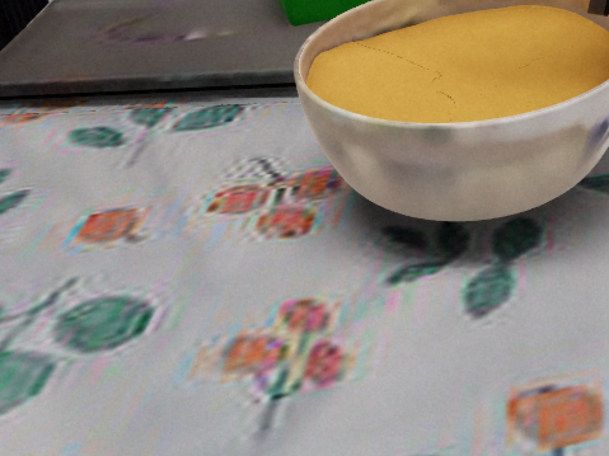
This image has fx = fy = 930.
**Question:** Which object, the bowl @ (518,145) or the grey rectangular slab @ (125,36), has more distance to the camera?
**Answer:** the grey rectangular slab

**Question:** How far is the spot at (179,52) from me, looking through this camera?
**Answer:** 475 mm

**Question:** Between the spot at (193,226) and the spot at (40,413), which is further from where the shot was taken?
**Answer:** the spot at (193,226)

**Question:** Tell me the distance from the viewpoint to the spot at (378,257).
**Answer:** 326 mm

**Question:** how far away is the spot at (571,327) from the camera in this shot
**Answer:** 281 mm

